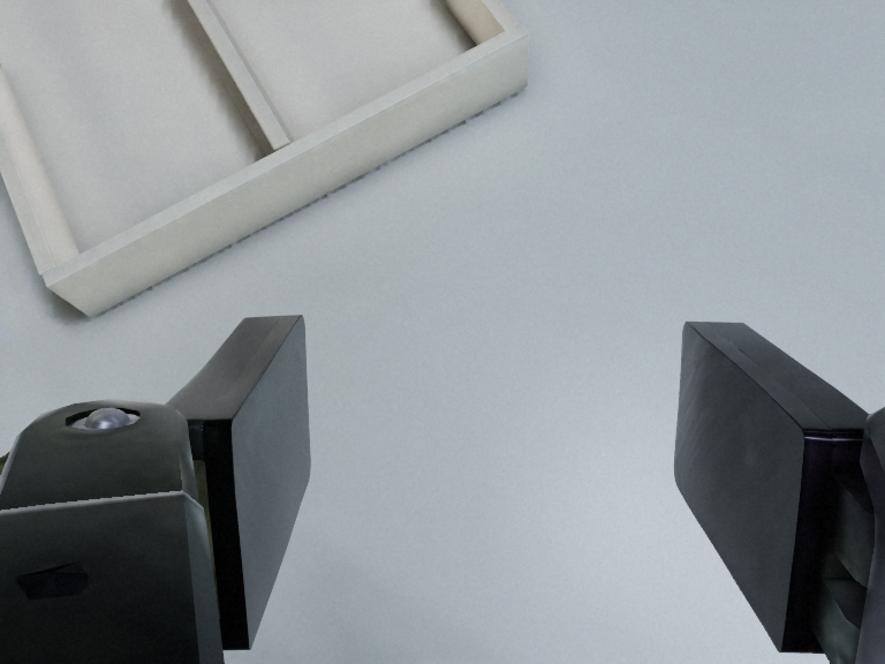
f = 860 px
In 3D, how far are the fingertips from the surface at (303, 518)?
16.8 centimeters
Alignment to the surface at (603, 449), two components please: lateral and vertical.
4.2 centimeters right, 6.6 centimeters down
From where this photo was taken, how far away is the surface at (809, 159)?
29.3 centimeters
